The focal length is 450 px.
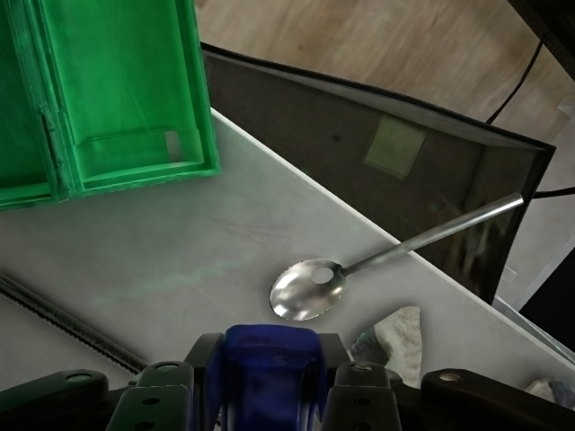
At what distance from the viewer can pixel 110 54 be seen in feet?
0.81

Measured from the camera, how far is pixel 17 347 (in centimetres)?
29.2

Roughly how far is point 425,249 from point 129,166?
33.1cm

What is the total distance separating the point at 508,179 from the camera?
409 millimetres

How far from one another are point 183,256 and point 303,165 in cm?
21.1

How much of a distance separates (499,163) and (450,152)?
0.167 ft

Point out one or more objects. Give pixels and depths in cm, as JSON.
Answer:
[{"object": "note", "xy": [398, 148], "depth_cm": 46.0}, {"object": "spoon", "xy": [293, 302], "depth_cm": 27.7}]

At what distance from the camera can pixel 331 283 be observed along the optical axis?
0.919 feet

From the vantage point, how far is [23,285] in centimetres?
28.3

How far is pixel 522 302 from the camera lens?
0.54 m

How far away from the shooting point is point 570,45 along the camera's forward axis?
0.67m

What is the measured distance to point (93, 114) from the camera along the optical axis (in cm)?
24.6

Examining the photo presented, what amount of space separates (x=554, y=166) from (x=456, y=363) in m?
0.48

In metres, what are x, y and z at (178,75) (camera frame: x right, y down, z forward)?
(-0.061, -0.077, 0.250)

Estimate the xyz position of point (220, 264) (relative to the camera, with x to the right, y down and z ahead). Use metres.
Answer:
(-0.041, 0.030, 0.279)

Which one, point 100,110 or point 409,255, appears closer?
point 100,110

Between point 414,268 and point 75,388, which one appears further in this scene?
point 414,268

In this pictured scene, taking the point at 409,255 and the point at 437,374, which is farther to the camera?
the point at 409,255
